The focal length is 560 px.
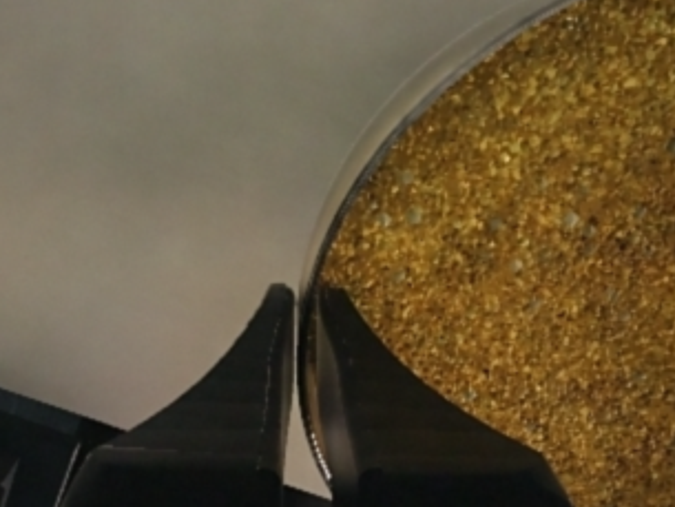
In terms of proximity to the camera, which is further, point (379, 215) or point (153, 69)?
point (153, 69)

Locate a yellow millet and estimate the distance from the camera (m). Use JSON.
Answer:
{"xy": [485, 178], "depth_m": 0.113}

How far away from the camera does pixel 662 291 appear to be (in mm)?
132

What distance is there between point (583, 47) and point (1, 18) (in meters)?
0.184

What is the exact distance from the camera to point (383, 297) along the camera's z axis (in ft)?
0.405

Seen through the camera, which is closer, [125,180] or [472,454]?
[472,454]

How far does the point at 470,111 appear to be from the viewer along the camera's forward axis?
0.108 m

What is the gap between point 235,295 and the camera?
0.230m

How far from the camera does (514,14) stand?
3.83 inches

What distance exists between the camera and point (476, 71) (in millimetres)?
106

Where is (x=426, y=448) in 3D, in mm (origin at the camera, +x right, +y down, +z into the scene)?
(9, 21, 63)

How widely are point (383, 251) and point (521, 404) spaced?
5.2 centimetres

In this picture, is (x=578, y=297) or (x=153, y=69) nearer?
(x=578, y=297)

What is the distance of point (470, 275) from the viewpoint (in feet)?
0.406

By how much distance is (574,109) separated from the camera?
110mm

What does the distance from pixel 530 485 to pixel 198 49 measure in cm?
17.7

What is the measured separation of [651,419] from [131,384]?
197mm

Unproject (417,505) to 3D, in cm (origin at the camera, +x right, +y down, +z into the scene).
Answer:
(0.7, 2.5, 5.7)
